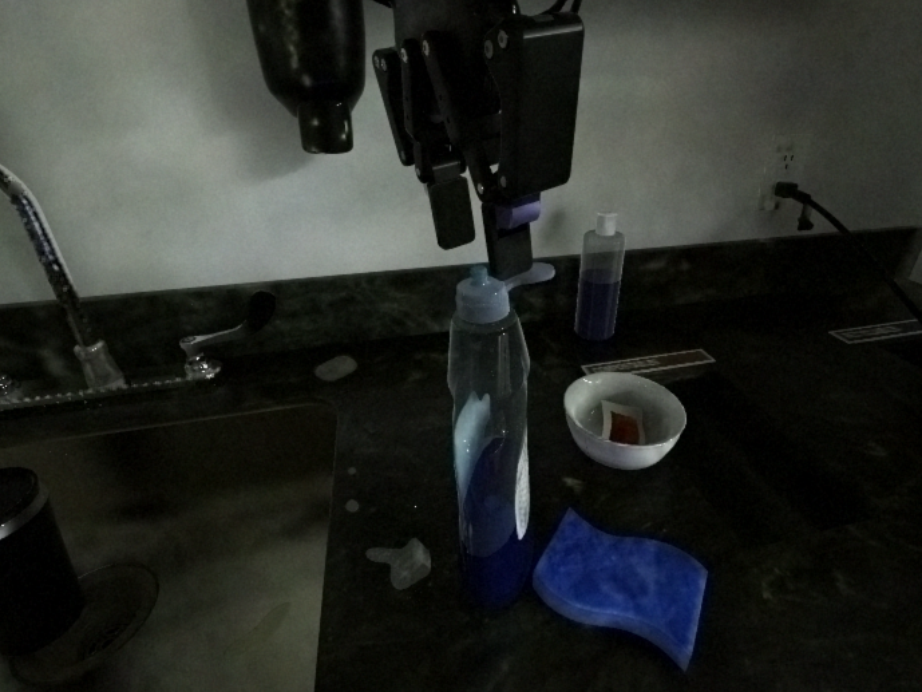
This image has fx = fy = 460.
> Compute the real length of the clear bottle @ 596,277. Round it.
approx. 0.15 m
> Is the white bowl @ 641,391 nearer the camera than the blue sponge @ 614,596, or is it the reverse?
the blue sponge
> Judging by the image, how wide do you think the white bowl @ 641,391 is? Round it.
approx. 0.11 m
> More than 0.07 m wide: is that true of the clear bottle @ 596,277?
no
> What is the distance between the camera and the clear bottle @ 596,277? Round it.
approx. 0.63 m
